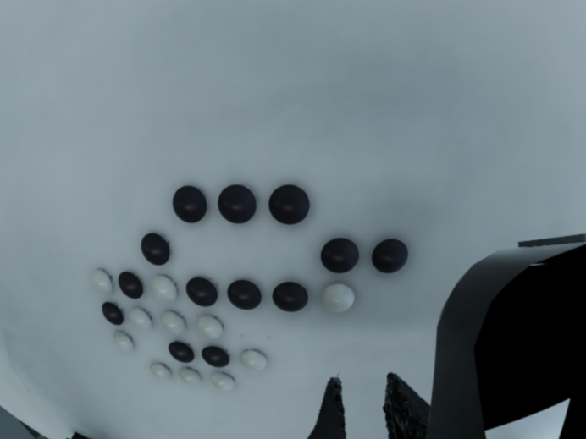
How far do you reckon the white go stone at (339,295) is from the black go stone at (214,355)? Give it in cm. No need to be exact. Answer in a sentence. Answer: In the real scene, the white go stone at (339,295) and the black go stone at (214,355) are separated by 9 centimetres, point to point.
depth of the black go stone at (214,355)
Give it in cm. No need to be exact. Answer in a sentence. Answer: Judging by eye, the black go stone at (214,355) is 16 centimetres from the camera.
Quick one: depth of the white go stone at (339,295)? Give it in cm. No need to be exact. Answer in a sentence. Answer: The white go stone at (339,295) appears at a camera distance of 14 centimetres.
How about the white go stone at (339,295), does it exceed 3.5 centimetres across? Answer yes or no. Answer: no
